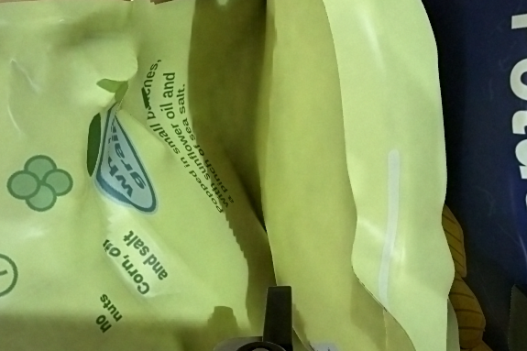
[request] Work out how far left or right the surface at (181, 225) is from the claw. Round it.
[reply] left: 7 cm
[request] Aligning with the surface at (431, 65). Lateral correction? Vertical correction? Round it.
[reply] right: 1 cm; up: 7 cm
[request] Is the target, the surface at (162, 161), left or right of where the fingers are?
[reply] left
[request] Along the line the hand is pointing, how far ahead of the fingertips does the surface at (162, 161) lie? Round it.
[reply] 6 cm
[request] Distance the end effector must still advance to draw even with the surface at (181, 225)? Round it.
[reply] 5 cm
